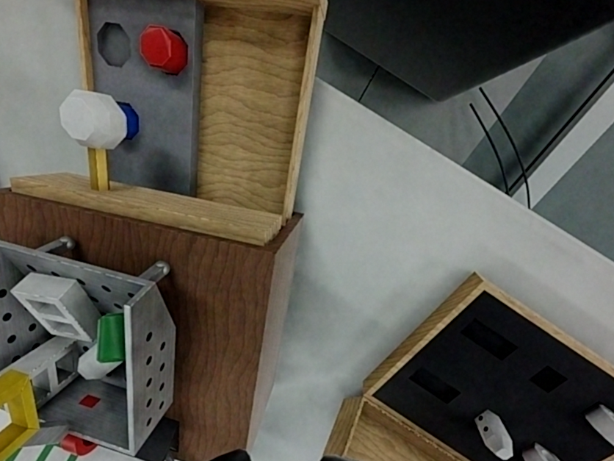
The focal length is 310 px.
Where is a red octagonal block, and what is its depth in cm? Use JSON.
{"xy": [167, 45], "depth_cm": 15.6}
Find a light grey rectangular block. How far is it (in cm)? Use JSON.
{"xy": [60, 300], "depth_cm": 12.3}
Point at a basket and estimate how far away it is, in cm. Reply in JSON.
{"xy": [86, 403], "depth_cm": 15.2}
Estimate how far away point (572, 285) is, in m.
0.189
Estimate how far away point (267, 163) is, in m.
0.191
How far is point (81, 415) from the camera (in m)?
0.147
